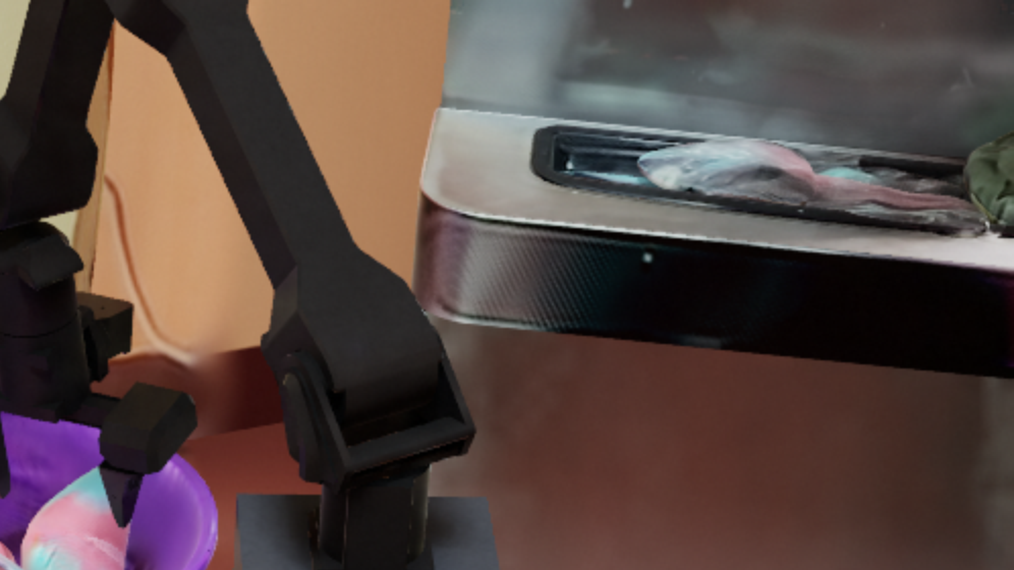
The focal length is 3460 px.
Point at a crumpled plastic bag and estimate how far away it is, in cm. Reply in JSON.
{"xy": [960, 212], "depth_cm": 221.4}
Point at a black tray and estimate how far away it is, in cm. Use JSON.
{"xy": [615, 149], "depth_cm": 230.1}
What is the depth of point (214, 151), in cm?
185.0
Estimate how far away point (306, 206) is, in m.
1.82
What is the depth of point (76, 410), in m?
2.17
